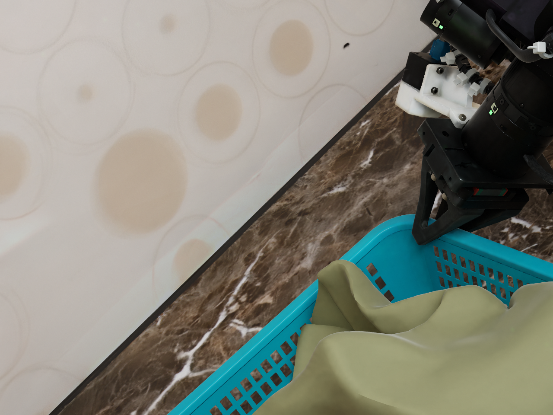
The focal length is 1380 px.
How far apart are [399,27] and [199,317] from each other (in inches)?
17.24

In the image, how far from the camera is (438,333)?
921 mm

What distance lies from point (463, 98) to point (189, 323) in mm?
391

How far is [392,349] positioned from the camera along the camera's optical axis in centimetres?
87.3

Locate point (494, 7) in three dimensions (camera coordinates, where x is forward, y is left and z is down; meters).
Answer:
(0.942, -0.149, -0.136)

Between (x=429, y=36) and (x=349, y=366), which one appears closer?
(x=349, y=366)

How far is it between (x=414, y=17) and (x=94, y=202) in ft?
1.48

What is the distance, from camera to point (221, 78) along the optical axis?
4.580ft

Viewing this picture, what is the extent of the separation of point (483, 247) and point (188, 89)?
44.8 cm

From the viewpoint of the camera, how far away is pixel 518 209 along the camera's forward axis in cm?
103.8

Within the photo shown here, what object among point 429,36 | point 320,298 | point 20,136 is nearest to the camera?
point 320,298

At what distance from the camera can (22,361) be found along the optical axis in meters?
1.30

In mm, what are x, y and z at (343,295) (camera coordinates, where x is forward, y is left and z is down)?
(1033, -50, 66)

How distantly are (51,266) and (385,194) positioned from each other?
327mm

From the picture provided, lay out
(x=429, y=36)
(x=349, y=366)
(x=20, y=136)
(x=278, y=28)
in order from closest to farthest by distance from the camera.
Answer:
(x=349, y=366), (x=20, y=136), (x=278, y=28), (x=429, y=36)

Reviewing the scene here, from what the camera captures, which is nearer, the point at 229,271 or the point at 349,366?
the point at 349,366

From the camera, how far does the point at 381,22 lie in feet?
4.99

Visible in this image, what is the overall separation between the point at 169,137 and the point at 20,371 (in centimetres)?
27.0

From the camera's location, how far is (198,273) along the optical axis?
1.36 metres

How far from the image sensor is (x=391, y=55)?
1539mm

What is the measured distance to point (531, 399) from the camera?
0.83 m

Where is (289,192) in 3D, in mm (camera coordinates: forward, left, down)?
(1409, -13, -15)
